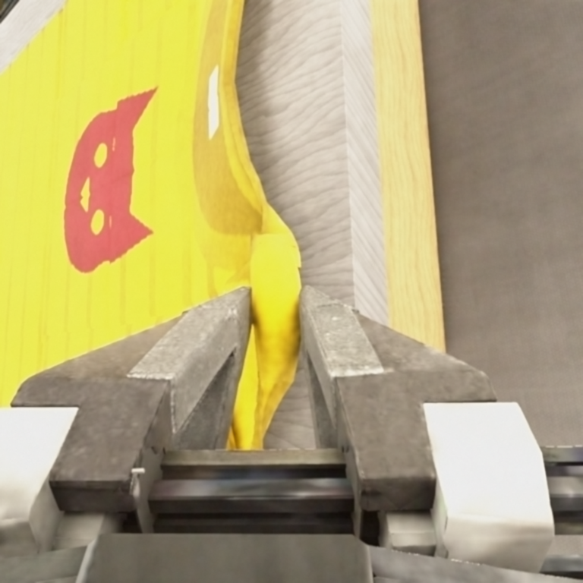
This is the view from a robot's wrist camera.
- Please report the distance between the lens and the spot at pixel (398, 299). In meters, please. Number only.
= 0.245
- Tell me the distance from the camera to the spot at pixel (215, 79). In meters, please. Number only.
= 0.223
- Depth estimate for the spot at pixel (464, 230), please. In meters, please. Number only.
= 0.271
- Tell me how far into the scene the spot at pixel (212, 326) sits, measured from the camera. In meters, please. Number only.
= 0.122
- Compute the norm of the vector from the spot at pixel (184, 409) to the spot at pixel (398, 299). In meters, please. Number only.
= 0.161
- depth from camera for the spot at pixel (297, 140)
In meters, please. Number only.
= 0.214
